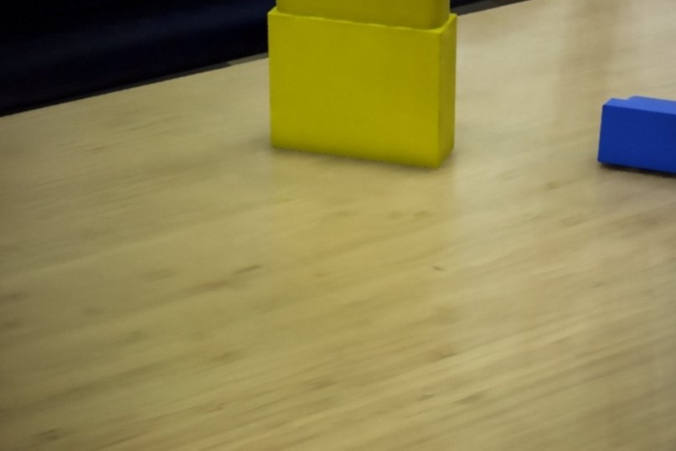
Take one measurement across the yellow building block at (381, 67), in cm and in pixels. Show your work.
Physical span ≈ 9.9 cm
Edge pixels: (269, 65), (455, 69)
Span in the image = √((455 - 269)² + (69 - 65)²) = 186 px
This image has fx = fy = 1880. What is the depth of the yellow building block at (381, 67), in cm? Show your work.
Depth = focal length × physical span / span in the image = 1880 × 9.9 / 186 = 100.1 cm
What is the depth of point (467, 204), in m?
0.956
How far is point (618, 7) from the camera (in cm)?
123.9
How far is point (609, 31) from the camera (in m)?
1.197
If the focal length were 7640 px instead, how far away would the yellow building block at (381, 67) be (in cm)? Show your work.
Depth = focal length × physical span / span in the image = 7640 × 9.9 / 186 = 406.6 cm
